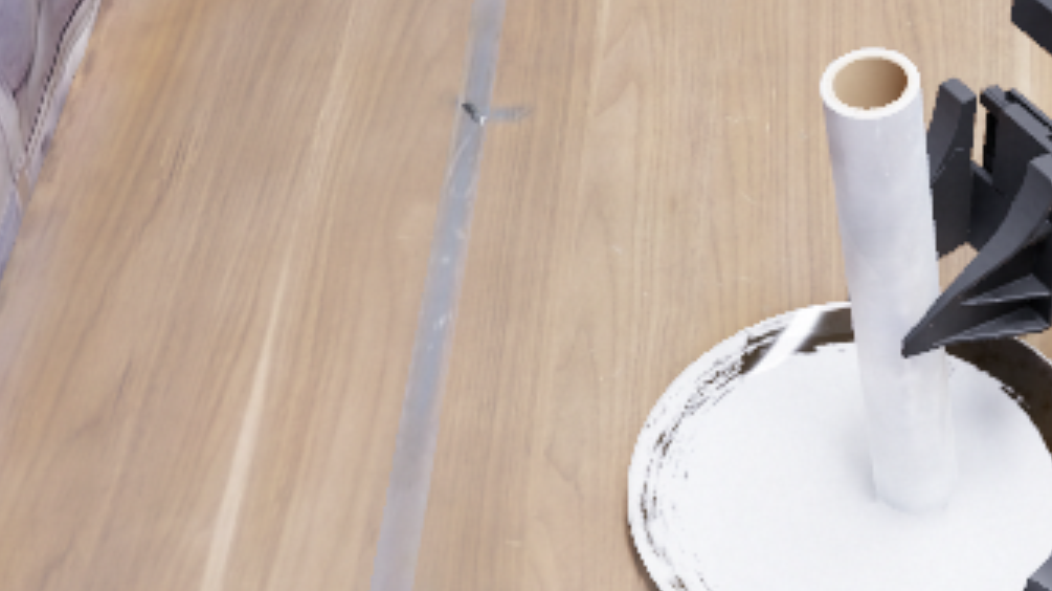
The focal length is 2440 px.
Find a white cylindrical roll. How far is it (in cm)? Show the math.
Location: (893, 127)
Endpoints: (848, 286), (938, 276)
Size in pixels = sqrt((938 - 848)^2 + (286 - 276)^2) = 91 px
True size: about 4.5 cm
Depth = focal length * true size / size in pixels = 2440 * 4.5 / 91 = 120.7 cm
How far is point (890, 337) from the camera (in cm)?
121.6
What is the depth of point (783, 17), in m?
1.63
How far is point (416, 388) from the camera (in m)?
1.41
